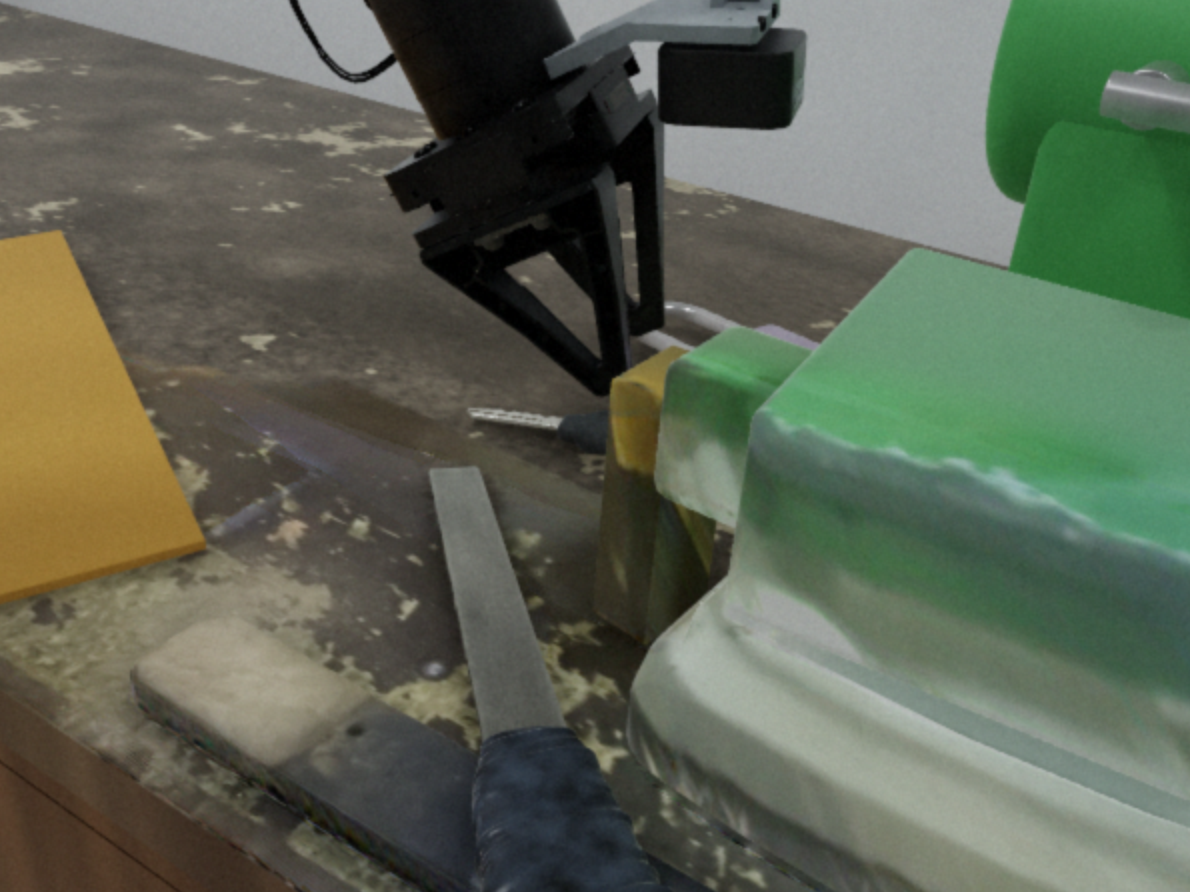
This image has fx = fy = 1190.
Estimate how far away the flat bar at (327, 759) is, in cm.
32.1
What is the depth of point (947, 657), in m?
0.258
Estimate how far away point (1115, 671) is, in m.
0.238
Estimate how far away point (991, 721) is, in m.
0.269
